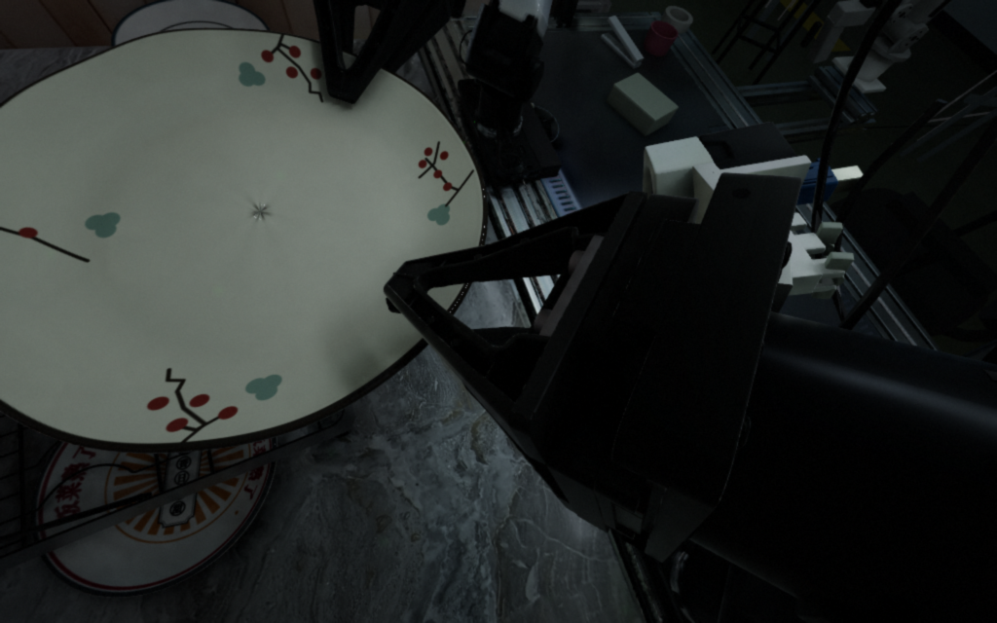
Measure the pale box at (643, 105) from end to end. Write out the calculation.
Actual size ≈ 11.1 cm
Edges: (616, 82), (665, 124)
Apparent size = √((665 - 616)² + (124 - 82)²) = 65 px
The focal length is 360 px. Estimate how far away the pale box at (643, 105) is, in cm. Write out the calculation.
Distance = focal length × actual size / apparent size = 360 × 11.1 / 65 = 61.5 cm
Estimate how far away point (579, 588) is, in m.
0.35
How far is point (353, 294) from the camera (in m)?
0.16
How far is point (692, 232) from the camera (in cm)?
6.6
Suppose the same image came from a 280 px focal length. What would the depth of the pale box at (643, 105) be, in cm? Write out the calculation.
Distance = focal length × actual size / apparent size = 280 × 11.1 / 65 = 47.8 cm
